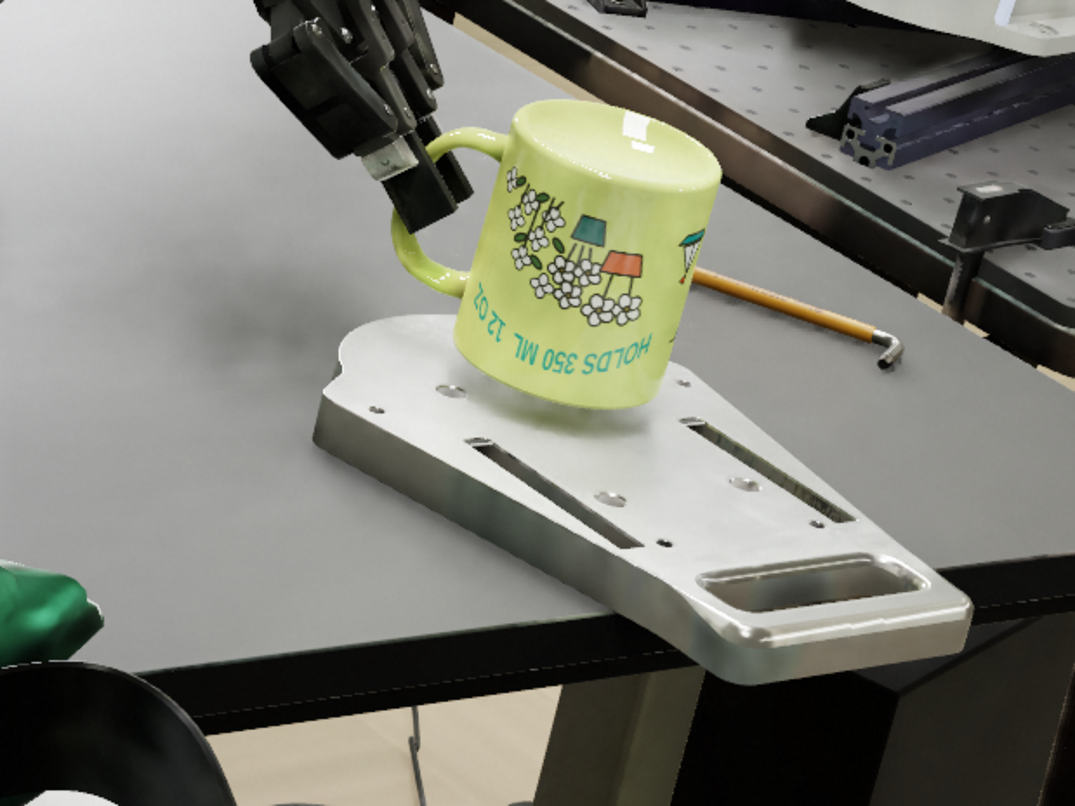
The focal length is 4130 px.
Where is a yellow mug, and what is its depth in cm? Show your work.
Position in the image: (596, 289)
Endpoints: (503, 383), (583, 100)
Apparent size = √((583 - 503)² + (383 - 100)²) = 294 px
Real size ≈ 12.0 cm
Distance = focal length · real size / apparent size = 4130 · 12.0 / 294 = 168.6 cm
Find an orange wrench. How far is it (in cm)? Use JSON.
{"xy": [733, 285], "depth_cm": 187.7}
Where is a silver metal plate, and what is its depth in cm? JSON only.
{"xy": [612, 518], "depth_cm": 154.7}
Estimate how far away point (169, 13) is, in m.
2.083
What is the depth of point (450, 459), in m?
1.563
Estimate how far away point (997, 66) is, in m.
2.194
